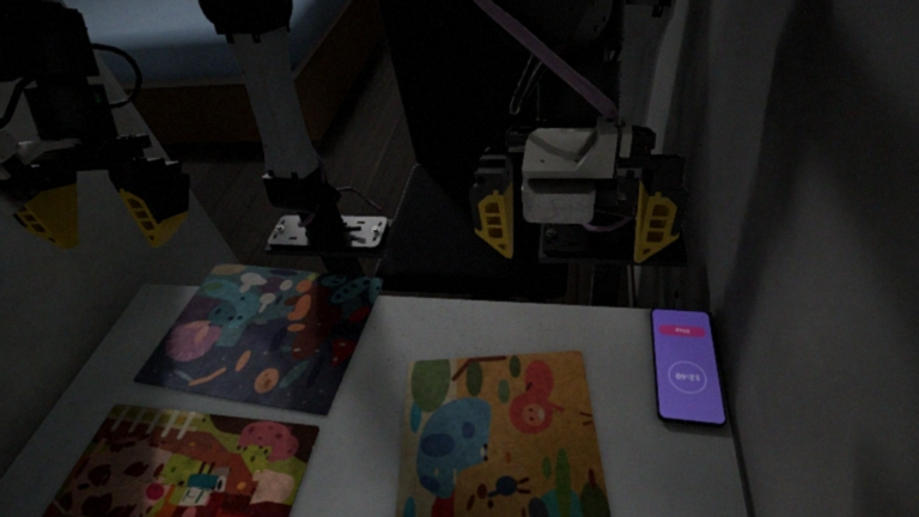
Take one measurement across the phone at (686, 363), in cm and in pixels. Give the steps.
Actual size ≈ 7.6 cm
Edge pixels: (653, 368), (716, 360)
Apparent size = √((716 − 653)² + (368 − 360)²) = 64 px
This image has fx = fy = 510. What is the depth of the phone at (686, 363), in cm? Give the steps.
Distance from the camera = focal length × actual size ÷ apparent size = 510 × 7.6 ÷ 64 = 60.6 cm
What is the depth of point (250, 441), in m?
0.646
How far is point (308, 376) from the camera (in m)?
0.699
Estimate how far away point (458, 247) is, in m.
1.235
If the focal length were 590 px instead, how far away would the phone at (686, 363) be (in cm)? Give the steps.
Distance from the camera = focal length × actual size ÷ apparent size = 590 × 7.6 ÷ 64 = 70.1 cm
